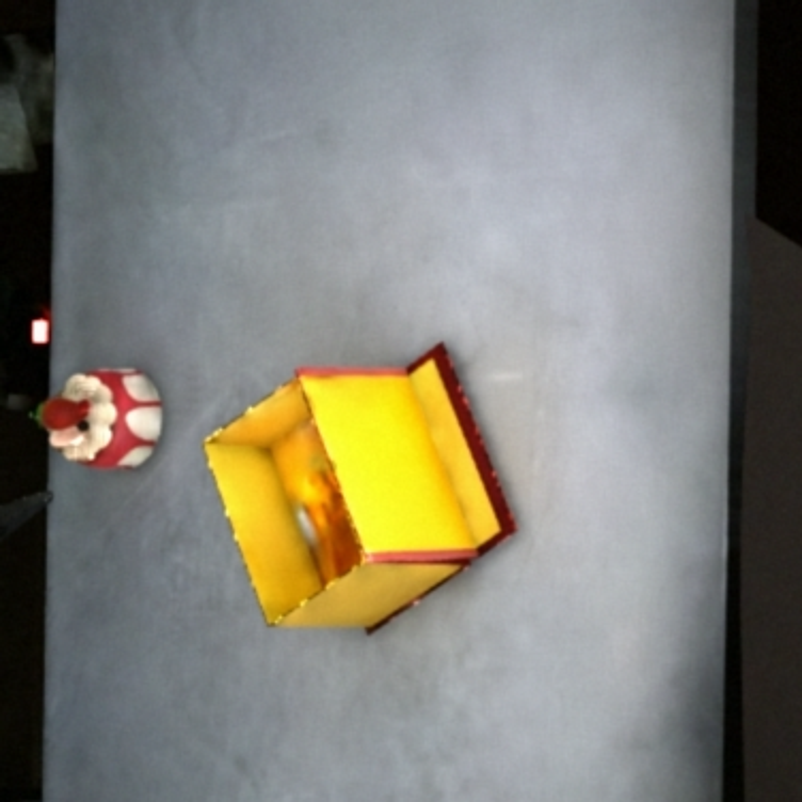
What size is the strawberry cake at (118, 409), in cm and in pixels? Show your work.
Real span ≈ 7.6 cm
Opposite edges: (64, 455), (151, 382)
Apparent span = √((151 - 64)² + (455 - 382)²) = 114 px
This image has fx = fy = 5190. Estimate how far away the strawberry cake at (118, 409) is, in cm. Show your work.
Distance = focal length × real span / apparent span = 5190 × 7.6 / 114 = 346.0 cm
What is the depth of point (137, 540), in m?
3.501
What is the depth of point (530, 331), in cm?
329.3
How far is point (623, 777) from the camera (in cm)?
323.5
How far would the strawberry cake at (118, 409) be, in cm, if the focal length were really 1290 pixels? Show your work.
Distance = focal length × real span / apparent span = 1290 × 7.6 / 114 = 86.0 cm
